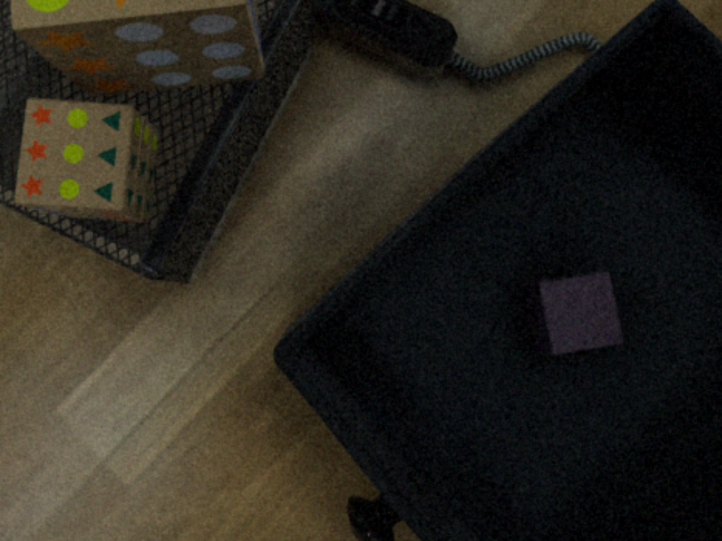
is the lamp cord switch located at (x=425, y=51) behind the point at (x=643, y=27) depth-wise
Yep

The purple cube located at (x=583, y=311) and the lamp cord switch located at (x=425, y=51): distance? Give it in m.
The segment joining the purple cube located at (x=583, y=311) and the lamp cord switch located at (x=425, y=51) has a length of 0.112 metres.

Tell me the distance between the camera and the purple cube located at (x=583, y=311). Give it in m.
The range from the camera to the purple cube located at (x=583, y=311) is 0.241 metres.

